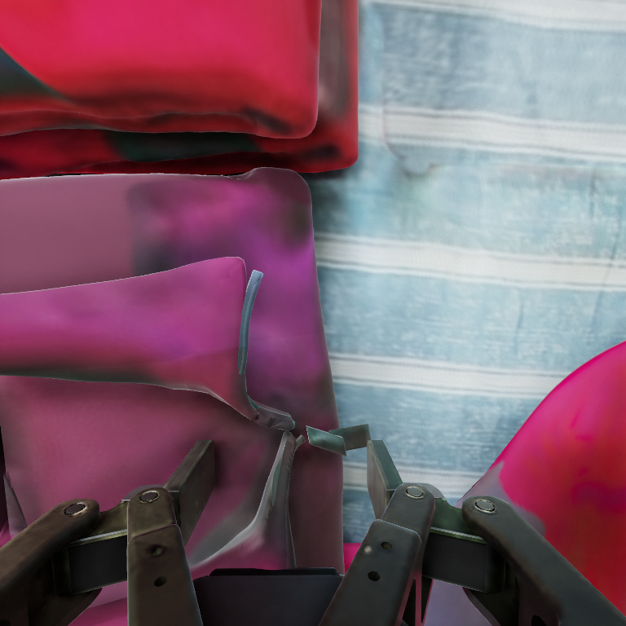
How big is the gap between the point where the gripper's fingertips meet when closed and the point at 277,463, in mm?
8

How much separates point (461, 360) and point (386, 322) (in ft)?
0.19

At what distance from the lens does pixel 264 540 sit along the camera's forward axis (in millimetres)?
135

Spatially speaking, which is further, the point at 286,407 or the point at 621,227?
the point at 621,227

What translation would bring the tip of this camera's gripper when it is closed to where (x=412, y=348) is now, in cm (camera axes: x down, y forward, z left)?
(-4.1, 7.0, -7.5)

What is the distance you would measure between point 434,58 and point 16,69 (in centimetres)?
20.9

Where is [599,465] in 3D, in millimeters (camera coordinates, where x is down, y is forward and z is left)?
(87, 194, -162)

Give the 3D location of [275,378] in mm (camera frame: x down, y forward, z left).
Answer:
(31, 164, 18)

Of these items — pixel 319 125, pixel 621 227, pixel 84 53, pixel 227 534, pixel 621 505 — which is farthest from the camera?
pixel 621 227

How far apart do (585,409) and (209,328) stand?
21.2 cm

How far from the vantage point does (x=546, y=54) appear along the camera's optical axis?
0.21 meters

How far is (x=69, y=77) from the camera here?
0.400 feet

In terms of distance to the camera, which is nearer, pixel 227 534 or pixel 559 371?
pixel 227 534

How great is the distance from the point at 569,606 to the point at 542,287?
0.20 meters

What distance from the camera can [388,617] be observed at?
6.1 centimetres

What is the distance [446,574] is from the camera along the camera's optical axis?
0.10m

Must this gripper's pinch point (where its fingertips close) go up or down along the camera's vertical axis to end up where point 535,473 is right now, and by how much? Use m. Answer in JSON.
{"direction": "down", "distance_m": 0.029}

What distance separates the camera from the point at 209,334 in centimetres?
12.2

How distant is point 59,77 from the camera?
0.12 metres

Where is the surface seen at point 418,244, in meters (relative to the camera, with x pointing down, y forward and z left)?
(-0.044, 0.218, -0.067)

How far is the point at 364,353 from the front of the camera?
22.5cm

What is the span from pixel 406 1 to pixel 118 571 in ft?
0.98

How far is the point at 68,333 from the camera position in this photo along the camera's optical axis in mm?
113

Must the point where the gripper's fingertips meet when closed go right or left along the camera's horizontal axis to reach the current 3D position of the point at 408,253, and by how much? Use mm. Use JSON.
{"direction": "right", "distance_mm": 70}

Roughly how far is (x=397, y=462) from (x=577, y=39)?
0.29m

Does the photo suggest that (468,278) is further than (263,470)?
Yes

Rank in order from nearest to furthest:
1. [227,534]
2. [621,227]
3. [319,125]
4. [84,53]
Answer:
[84,53] → [227,534] → [319,125] → [621,227]
